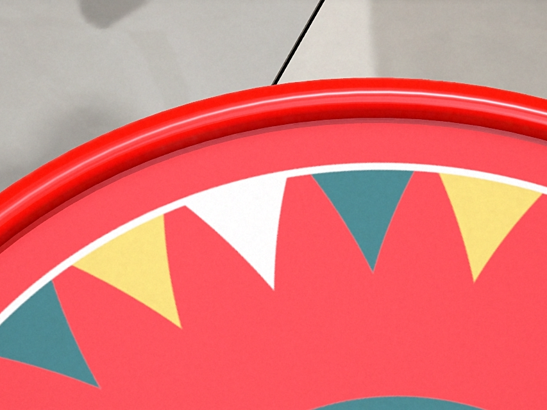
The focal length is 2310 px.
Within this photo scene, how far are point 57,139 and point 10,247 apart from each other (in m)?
0.237

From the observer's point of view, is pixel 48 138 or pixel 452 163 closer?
pixel 452 163

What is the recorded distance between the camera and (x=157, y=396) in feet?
1.426

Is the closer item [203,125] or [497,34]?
[203,125]

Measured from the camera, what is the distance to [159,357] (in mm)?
438

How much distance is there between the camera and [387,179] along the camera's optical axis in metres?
0.460

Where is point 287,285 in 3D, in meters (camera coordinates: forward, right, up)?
(0.448, 0.003, -0.016)

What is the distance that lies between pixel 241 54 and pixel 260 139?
241 mm

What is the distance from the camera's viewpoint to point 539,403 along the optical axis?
0.439 m

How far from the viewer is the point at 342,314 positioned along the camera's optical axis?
44.5 centimetres

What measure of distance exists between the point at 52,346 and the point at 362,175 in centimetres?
7.2

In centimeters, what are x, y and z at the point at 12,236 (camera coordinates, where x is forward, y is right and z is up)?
(44.8, -5.1, -0.6)

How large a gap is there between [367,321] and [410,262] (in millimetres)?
16

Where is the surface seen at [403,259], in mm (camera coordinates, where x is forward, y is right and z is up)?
(452, 26, -11)

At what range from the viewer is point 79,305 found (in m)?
0.442

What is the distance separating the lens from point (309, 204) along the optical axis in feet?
1.497

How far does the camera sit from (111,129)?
685mm

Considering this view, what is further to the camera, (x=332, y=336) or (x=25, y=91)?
(x=25, y=91)

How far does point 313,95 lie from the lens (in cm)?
46.3

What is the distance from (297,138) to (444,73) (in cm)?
24.5

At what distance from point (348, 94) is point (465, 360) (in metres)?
0.061
